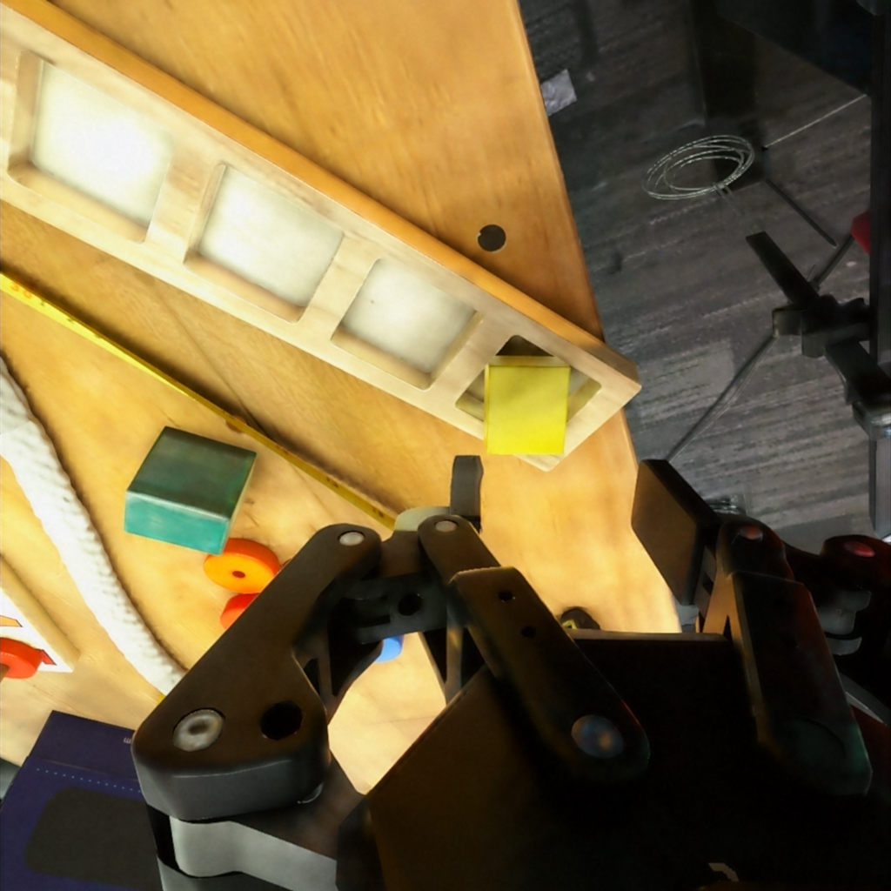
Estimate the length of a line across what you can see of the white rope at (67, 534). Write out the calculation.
Physical span ≈ 1.9 cm
Endpoints: (54, 543), (90, 521)
Span in pixels = √((90 − 54)² + (543 − 521)²) = 42 px
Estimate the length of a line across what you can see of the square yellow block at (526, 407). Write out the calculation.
Physical span ≈ 3.5 cm
Endpoints: (525, 454), (528, 355)
Span in pixels = √((528 − 525)² + (454 − 355)²) = 99 px
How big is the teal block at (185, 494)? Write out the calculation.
Physical span ≈ 4.6 cm
Endpoints: (171, 543), (203, 436)
Span in pixels = √((203 − 171)² + (543 − 436)²) = 112 px
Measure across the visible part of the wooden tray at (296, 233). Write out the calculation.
Physical span ≈ 5.5 cm
Endpoints: (244, 320), (332, 174)
Span in pixels = √((332 − 244)² + (320 − 174)²) = 170 px
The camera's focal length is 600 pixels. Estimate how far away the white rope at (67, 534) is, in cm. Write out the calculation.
Distance from the camera = focal length × physical span / span in pixels = 600 × 1.9 / 42 = 27.1 cm
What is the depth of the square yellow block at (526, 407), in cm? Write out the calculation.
Distance from the camera = focal length × physical span / span in pixels = 600 × 3.5 / 99 = 21.2 cm
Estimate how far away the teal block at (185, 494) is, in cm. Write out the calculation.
Distance from the camera = focal length × physical span / span in pixels = 600 × 4.6 / 112 = 24.6 cm
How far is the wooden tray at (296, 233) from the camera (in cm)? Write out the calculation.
Distance from the camera = focal length × physical span / span in pixels = 600 × 5.5 / 170 = 19.4 cm
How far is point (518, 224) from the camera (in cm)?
19.0
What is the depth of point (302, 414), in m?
0.248
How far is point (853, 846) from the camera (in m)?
0.065
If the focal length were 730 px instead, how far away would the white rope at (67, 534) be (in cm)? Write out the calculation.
Distance from the camera = focal length × physical span / span in pixels = 730 × 1.9 / 42 = 33.0 cm
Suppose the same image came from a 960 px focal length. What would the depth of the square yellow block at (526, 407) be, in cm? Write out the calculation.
Distance from the camera = focal length × physical span / span in pixels = 960 × 3.5 / 99 = 33.9 cm
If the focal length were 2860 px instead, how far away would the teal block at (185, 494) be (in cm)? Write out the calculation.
Distance from the camera = focal length × physical span / span in pixels = 2860 × 4.6 / 112 = 117.5 cm
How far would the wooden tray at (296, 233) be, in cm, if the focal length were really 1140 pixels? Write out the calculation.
Distance from the camera = focal length × physical span / span in pixels = 1140 × 5.5 / 170 = 36.9 cm
